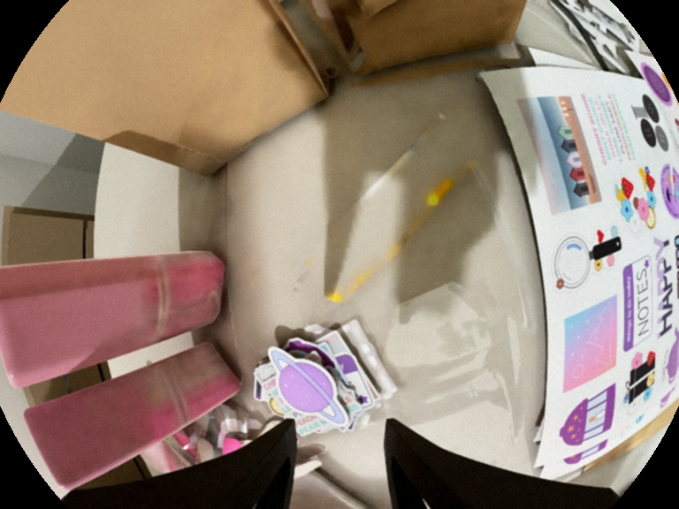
What's the z-distance of the spot at [282, 458] from the camera?
[1] 0.010 m
[2] 0.054 m
[3] 0.017 m
[4] 0.031 m
[2] 0.054 m
So how far away from us is the purple planet sticker at [301, 379] in this picture?
[1] 0.236 m
[2] 0.113 m
[2] 0.113 m
Q: distance between the purple planet sticker at [301, 379] and the spot at [160, 140]?
[1] 0.070 m
[2] 0.131 m
[2] 0.131 m
Please report the distance between the lens and the spot at [197, 79].
[1] 0.046 m
[2] 0.030 m
[3] 0.071 m
[4] 0.111 m
[3] 0.071 m
Give me the direct distance from the spot at [197, 79] to the spot at [216, 42].
0.018 m
